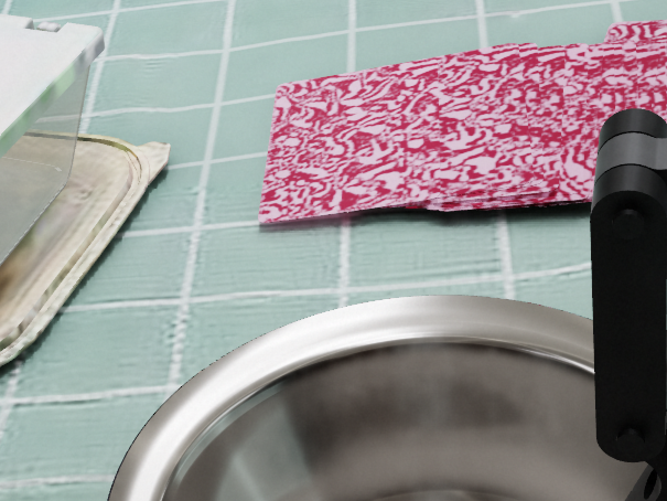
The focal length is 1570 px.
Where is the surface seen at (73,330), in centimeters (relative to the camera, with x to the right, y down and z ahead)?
(-7.7, 2.3, 45.9)

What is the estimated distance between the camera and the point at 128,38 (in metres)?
0.604

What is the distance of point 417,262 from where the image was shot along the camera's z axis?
0.467 meters

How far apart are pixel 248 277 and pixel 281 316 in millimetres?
23

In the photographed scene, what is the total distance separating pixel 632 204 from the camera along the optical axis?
0.251 m

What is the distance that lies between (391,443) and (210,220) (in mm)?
149

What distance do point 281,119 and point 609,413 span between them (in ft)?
0.910

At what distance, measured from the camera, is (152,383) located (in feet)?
1.431

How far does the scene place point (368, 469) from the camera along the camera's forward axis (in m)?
0.371

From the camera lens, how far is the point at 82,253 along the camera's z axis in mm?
484

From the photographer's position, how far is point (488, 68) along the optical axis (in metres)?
0.536

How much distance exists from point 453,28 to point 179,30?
10.6 cm

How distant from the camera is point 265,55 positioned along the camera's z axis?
58.1 centimetres

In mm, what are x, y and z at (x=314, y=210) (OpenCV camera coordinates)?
(-6, -12, 487)

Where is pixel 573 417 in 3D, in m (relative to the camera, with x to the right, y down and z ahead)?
(0.054, 0.038, 0.356)

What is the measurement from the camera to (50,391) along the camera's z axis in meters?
0.439

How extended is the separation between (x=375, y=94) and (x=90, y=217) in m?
0.109
